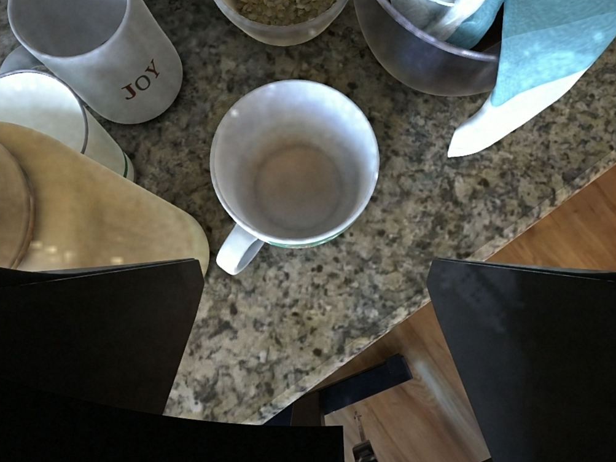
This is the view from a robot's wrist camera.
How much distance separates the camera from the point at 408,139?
361 mm.
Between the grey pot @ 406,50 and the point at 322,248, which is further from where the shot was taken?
The point at 322,248.
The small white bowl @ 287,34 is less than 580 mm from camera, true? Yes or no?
Yes.
